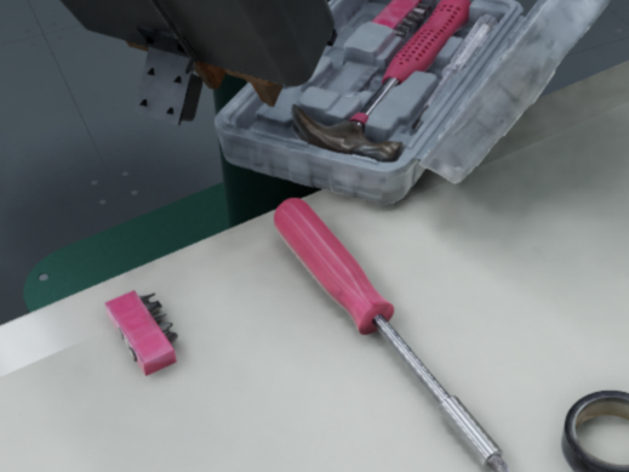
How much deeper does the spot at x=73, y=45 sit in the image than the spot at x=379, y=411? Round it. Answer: That's about 62 inches.
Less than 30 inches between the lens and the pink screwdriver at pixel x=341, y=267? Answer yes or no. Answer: yes
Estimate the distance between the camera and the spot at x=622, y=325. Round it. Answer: I'd estimate 20 inches.
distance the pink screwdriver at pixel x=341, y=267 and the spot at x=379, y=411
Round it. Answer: I'd say 3 inches.
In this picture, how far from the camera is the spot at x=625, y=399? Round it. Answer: About 19 inches.
